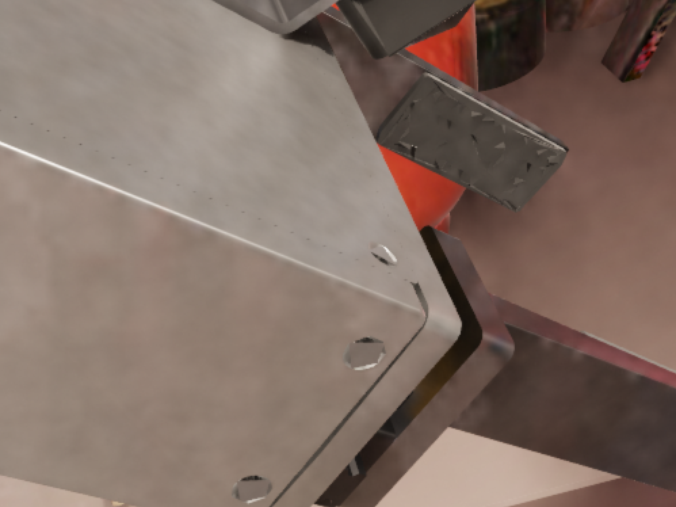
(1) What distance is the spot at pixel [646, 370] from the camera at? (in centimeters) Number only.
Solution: 18.7
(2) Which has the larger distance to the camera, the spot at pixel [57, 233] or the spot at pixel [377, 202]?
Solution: spot at pixel [377, 202]
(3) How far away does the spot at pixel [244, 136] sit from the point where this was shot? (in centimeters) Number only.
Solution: 13.5
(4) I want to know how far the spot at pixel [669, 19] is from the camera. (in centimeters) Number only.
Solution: 116.3
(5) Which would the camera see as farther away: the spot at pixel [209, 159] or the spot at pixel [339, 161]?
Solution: spot at pixel [339, 161]
